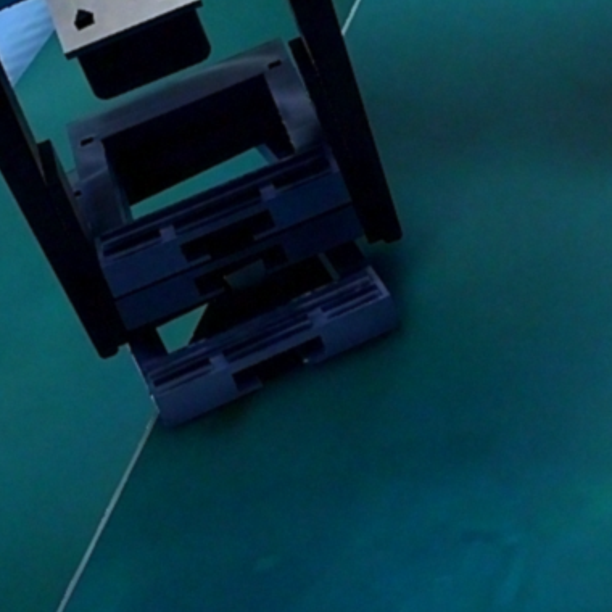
Query: Work out which of point (66, 562) and point (250, 451) is closer to the camera. Answer in a sentence.
Result: Comparing point (66, 562) with point (250, 451), the nearer to the camera is point (250, 451).
Query: How far is point (250, 451) away from point (81, 551)? (Unit: mm) Answer in a sentence.
Result: The straight-line distance between point (250, 451) and point (81, 551) is 1618 millimeters.
Query: Figure out whether point (81, 551) or point (202, 438) is nearer the camera. Answer in a sentence.
Result: Comparing how far point (202, 438) and point (81, 551) are from the camera, the nearer is point (202, 438).
Query: What distance separates point (514, 564) from the camera? (Unit: mm) Answer in a sentence.
Result: Point (514, 564) has a depth from the camera of 561 millimeters.
Query: What's the z-distance of point (495, 111) from the camera? (Unit: mm) Answer in a sentence.
Result: The image puts point (495, 111) at a depth of 721 millimeters.
Query: How far off is point (272, 63) from whoever took this picture? (Unit: mm) Answer in a sentence.
Result: From the lens, point (272, 63) is about 704 millimeters away.
